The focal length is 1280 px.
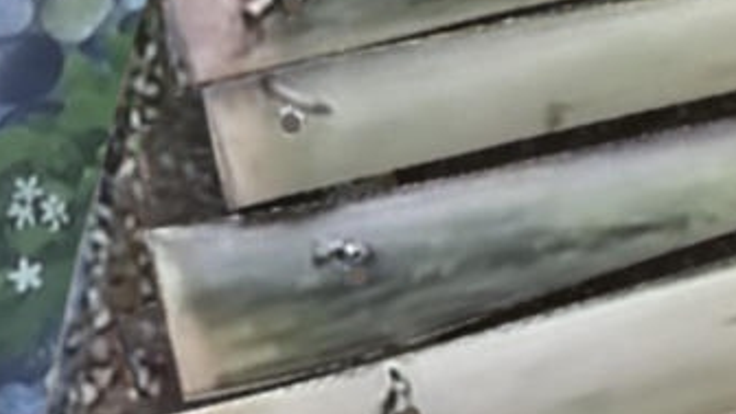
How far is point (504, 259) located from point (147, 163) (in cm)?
8.4

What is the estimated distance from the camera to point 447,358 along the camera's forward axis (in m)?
0.263

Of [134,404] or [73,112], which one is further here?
[73,112]

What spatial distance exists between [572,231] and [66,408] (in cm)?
11.6

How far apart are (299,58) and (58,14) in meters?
0.657

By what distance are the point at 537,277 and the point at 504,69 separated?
4.5 centimetres

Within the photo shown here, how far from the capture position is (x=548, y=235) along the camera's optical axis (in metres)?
0.272

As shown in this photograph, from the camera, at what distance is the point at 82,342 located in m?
0.283

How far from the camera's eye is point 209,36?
0.849 ft

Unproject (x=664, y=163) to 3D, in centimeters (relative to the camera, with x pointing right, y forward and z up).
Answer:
(6.5, 27.8, 1.0)

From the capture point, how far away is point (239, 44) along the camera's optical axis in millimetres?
260

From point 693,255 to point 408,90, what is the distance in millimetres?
88

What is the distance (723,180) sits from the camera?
11.00 inches

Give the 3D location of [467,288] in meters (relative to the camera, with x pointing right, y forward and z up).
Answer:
(0.021, 0.268, -0.017)

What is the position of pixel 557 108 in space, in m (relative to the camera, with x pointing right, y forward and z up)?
(0.040, 0.272, 0.021)

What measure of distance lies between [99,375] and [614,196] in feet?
0.389

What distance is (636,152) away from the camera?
27.8 cm

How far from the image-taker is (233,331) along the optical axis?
260 mm

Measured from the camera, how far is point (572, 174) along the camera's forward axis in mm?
274
